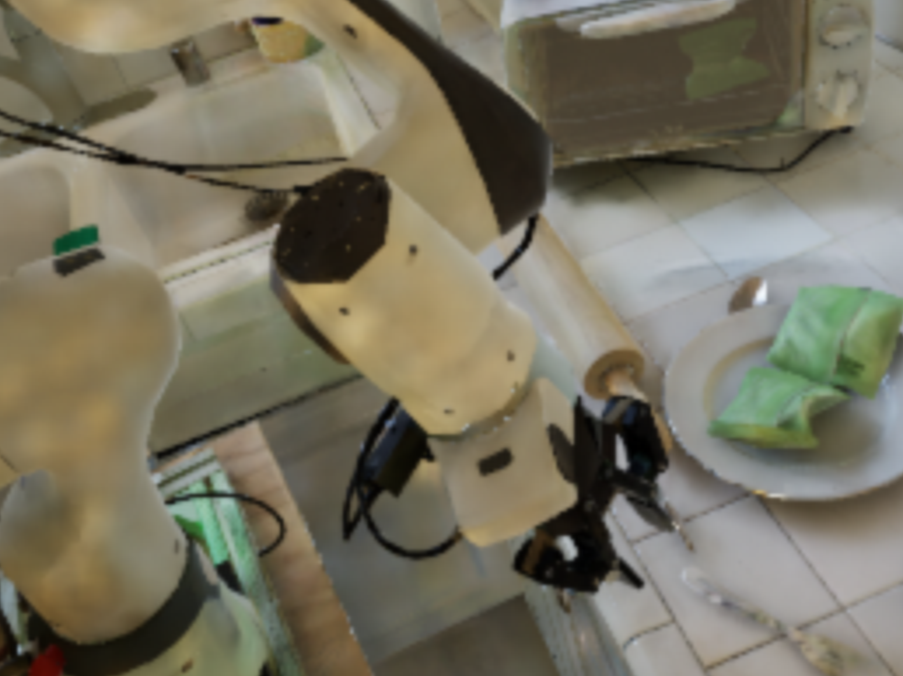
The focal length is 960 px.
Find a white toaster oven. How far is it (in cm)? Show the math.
Pixel: (638, 54)
Opposite edges: (500, 47), (874, 1)
Apparent size = √((874 - 500)² + (47 - 1)²) = 377 px
Real size ≈ 36.2 cm
Depth = focal length · real size / apparent size = 960 · 36.2 / 377 = 92.2 cm
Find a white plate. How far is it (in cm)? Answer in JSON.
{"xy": [701, 373], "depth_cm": 81.4}
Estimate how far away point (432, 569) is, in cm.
153.0
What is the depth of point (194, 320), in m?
1.108
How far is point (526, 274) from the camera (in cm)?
91.8
